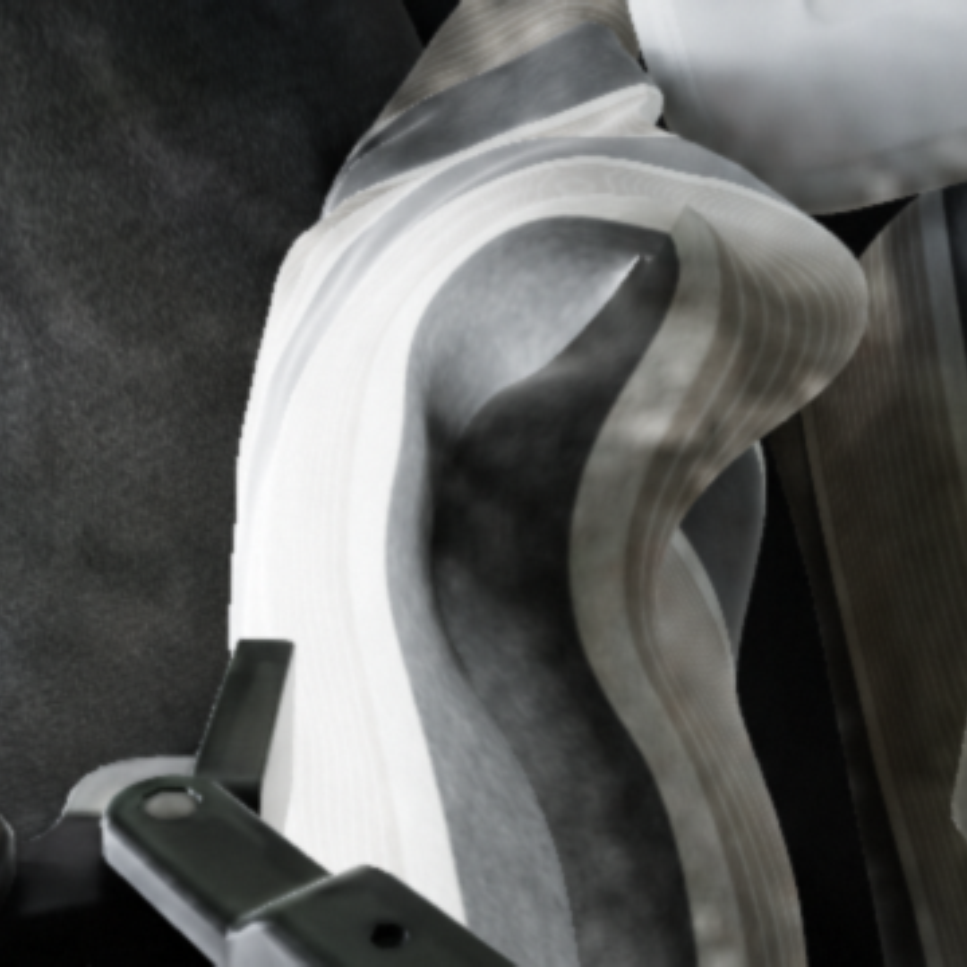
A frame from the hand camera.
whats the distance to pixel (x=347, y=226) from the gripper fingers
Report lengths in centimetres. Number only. 19.4
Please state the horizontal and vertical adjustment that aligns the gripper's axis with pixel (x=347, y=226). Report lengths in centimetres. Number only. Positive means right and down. [-4.4, -4.6]
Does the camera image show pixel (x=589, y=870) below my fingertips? yes
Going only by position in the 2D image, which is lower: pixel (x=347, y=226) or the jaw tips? the jaw tips
